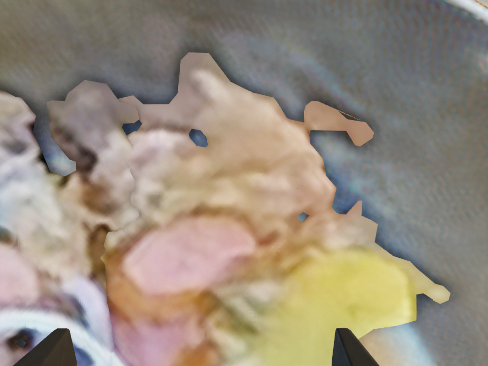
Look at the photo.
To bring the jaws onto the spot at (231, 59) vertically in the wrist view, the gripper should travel 48 mm up.
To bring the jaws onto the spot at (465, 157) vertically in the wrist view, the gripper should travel 28 mm up.
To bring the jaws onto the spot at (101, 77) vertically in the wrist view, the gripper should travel 40 mm up.
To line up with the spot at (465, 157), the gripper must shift right.
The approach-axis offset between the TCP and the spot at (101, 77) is 74 mm.
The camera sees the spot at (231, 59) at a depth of 169 mm.
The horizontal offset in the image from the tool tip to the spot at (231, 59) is 6 mm right.
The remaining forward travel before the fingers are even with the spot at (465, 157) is 44 mm.
